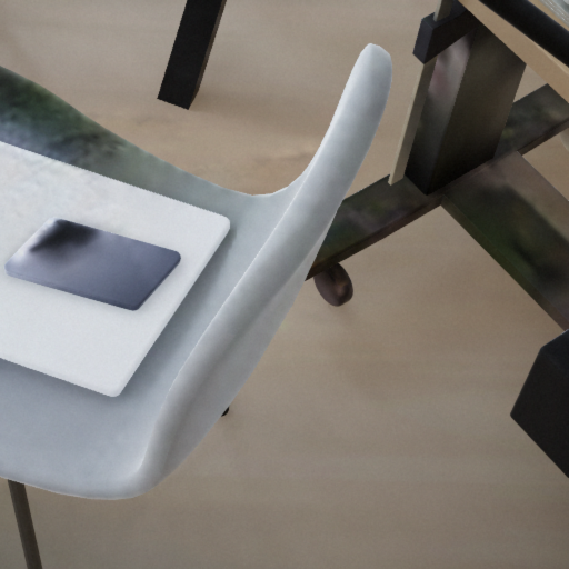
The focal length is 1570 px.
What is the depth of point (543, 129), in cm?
224.9
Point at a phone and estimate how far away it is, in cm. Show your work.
Position in the image: (125, 267)
Endpoints: (24, 244), (162, 283)
Size in the image = √((162 - 24)² + (283 - 244)²) = 143 px
Actual size ≈ 14.1 cm
Distance = focal length · actual size / size in the image = 1570 · 14.1 / 143 = 154.8 cm
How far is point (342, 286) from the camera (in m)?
2.090
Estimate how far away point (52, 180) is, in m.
1.602
